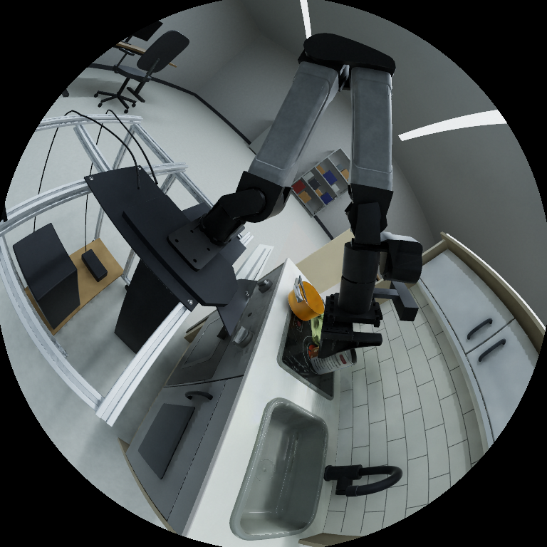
**The tap spout at (363, 470) is how far from the camera? Answer in cm.**
17.3 centimeters

**Which lies at a shorter distance from the camera: pixel (293, 119) or the oven knob at (239, 340)?**
pixel (293, 119)

**What's the distance to pixel (485, 314) from the camera position? Answer in cm.**
19.4 centimeters

**How far is the cupboard door at (472, 303) from me, looking through this camera? Answer in cm.**
23.4 centimeters

**Judge whether the grey door at (159, 448) lies more than 9.5 centimeters away from the camera. Yes or no?**
yes

**Tell me how far into the scene pixel (189, 228) sits, measured from the camera. Answer in cm.**
28.1 centimeters

